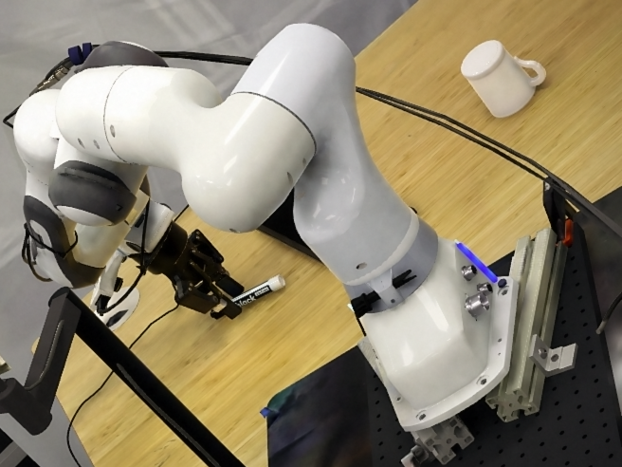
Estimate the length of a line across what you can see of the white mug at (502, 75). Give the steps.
Physical size: about 10.4 cm
Endpoints: (474, 47), (528, 101)
Size in the image = sqrt((528 - 474)^2 + (101 - 47)^2) = 76 px
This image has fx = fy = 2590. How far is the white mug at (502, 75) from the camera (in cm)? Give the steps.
Distance = focal length * physical size / size in the image = 2590 * 10.4 / 76 = 354.4 cm
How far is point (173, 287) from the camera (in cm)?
375.6
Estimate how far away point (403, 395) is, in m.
2.816
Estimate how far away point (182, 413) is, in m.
2.855
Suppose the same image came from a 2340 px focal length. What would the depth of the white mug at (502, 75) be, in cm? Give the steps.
Distance = focal length * physical size / size in the image = 2340 * 10.4 / 76 = 320.2 cm
